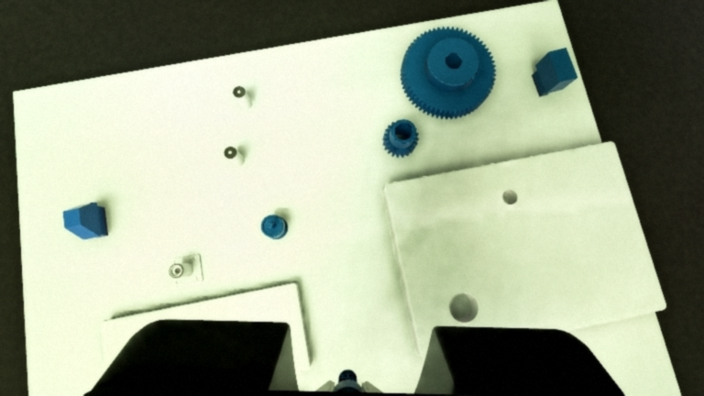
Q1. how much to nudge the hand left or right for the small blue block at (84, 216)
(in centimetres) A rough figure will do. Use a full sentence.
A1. The lateral offset of the small blue block at (84, 216) from the gripper fingertips is 15 cm left.

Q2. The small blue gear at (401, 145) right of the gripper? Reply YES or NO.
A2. YES

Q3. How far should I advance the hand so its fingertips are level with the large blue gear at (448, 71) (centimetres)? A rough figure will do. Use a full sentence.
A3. The approach-axis offset between the TCP and the large blue gear at (448, 71) is 14 cm.

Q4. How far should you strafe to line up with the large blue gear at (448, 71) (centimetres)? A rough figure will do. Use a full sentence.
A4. With respect to the gripper tips, the lateral displacement of the large blue gear at (448, 71) is 6 cm right.

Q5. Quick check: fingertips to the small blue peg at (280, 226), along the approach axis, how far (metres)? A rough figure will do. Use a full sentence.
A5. For the fingertips to be even with the small blue peg at (280, 226), the arm must advance 0.09 m.

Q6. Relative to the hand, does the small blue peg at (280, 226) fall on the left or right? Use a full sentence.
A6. The side of the gripper that the small blue peg at (280, 226) is on is the left.

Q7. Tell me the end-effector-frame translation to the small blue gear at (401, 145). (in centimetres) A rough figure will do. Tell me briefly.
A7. It's 3 cm right, 7 cm up and 12 cm forward.

